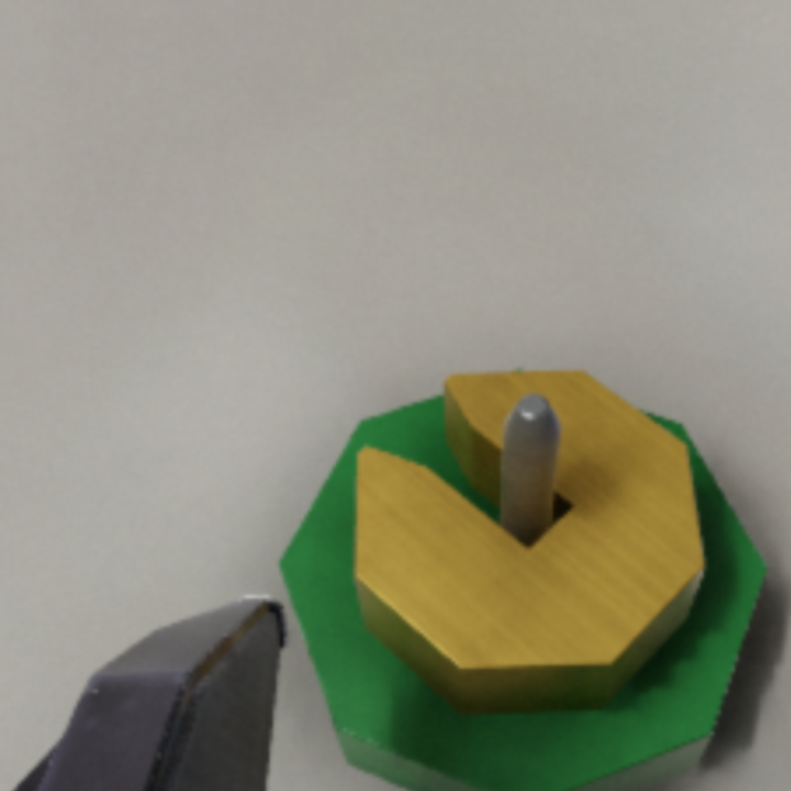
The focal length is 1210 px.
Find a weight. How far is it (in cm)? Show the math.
Location: (516, 628)
Endpoints: (357, 542), (700, 542)
Size in pixels = 700 - 357 = 343 px
Actual size ≈ 3.6 cm
Distance from the camera = focal length · actual size / size in pixels = 1210 · 3.6 / 343 = 12.7 cm
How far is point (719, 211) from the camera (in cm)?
18.4
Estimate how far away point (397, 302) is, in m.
0.175
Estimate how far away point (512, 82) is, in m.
0.200
